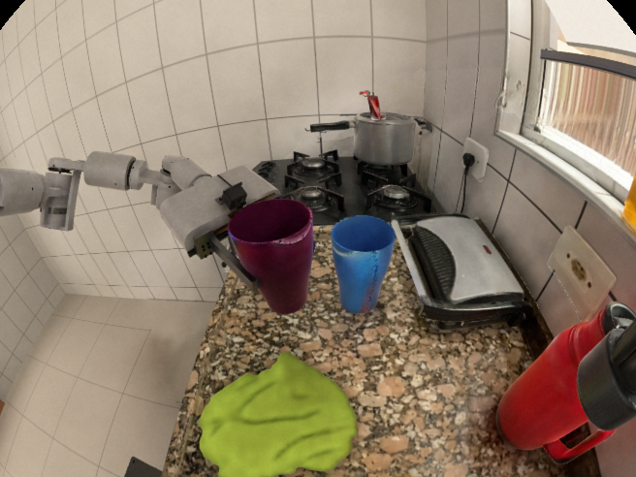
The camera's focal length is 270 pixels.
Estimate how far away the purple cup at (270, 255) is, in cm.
33.9
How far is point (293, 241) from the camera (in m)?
0.262
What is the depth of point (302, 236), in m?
0.267
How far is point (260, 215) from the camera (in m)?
0.328
